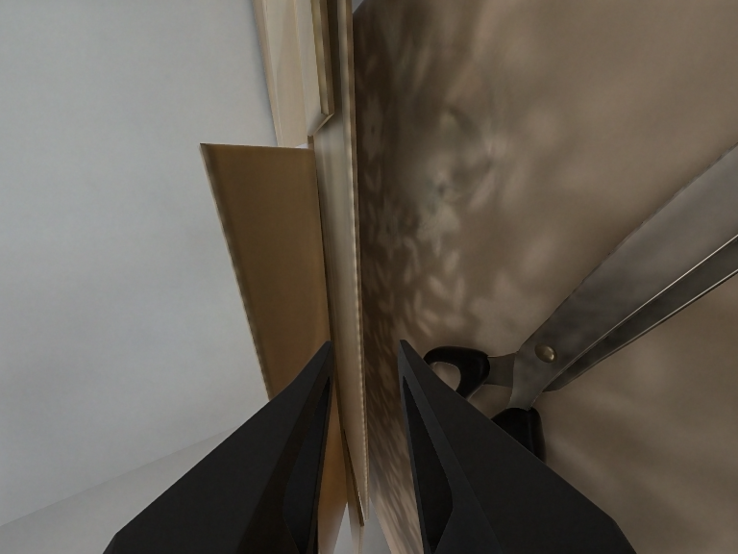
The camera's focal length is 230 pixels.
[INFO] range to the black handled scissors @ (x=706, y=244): 47 millimetres
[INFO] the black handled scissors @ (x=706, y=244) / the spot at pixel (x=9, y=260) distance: 615 millimetres
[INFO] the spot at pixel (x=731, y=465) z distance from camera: 51 millimetres
